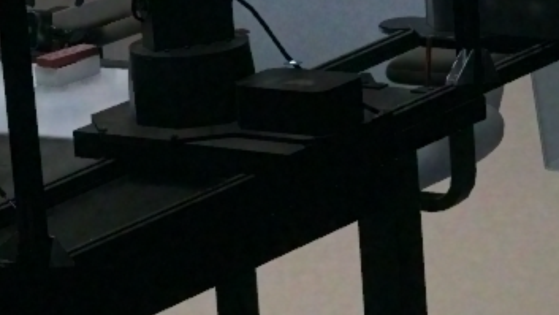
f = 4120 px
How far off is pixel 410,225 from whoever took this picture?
4.34 meters

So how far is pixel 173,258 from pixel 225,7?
0.34 meters

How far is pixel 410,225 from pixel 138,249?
0.51 meters

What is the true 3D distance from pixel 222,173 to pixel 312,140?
0.10 meters

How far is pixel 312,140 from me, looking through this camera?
4.06 meters

